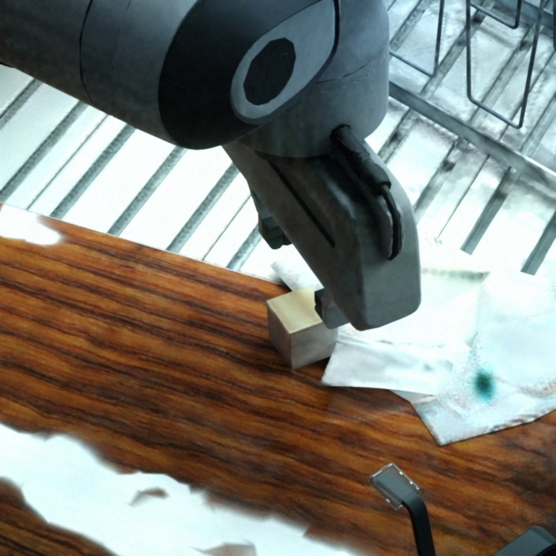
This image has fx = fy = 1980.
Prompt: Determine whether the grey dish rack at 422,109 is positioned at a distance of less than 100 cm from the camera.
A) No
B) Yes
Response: A

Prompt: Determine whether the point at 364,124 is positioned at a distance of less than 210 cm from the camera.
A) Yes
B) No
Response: A

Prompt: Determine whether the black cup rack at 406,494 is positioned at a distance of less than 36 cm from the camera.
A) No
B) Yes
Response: A

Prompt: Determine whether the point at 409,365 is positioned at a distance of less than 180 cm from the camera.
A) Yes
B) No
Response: A

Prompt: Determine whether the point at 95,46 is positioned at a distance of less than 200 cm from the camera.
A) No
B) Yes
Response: B

